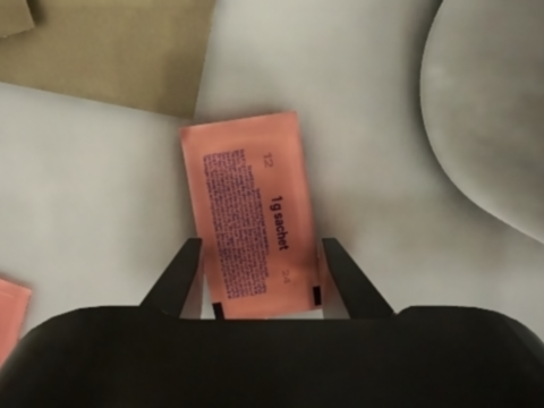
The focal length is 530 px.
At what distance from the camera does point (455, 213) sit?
178mm

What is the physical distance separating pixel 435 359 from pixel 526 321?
0.17m

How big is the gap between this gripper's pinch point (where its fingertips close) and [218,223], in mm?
15

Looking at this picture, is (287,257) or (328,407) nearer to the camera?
(328,407)

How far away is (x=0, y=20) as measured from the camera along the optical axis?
151mm

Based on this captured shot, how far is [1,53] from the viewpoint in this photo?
15.6 centimetres

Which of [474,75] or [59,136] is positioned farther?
[59,136]

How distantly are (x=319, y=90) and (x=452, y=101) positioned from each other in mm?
42

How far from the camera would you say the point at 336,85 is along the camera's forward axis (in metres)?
0.17

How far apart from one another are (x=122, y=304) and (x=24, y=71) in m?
0.08

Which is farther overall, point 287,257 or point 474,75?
point 287,257

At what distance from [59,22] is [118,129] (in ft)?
0.12

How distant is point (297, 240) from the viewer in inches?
6.20

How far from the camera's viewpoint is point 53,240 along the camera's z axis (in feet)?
0.57

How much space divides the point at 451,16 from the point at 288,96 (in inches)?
2.01

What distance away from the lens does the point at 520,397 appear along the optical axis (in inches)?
1.29

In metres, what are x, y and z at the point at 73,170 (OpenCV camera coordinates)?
(-0.064, -0.011, 0.168)

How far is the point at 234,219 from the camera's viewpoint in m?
0.16

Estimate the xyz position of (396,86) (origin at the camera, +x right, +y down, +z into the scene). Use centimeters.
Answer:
(3.9, -3.7, 16.6)

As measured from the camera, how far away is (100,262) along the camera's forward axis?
0.578ft

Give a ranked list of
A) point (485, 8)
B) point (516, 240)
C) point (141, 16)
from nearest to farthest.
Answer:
point (485, 8) < point (141, 16) < point (516, 240)

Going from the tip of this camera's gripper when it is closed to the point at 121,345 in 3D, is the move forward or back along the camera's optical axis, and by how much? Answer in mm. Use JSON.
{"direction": "back", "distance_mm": 118}

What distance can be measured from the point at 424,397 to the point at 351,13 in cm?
14.6

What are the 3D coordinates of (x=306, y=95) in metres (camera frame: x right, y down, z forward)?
(0.011, -0.034, 0.165)

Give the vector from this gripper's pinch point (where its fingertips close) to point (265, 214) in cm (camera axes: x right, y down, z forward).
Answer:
(0.2, -1.0, 0.2)

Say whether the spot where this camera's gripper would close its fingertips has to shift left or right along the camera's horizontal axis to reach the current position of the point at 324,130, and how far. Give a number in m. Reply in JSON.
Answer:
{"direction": "right", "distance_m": 0.021}

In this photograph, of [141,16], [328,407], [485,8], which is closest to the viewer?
[328,407]
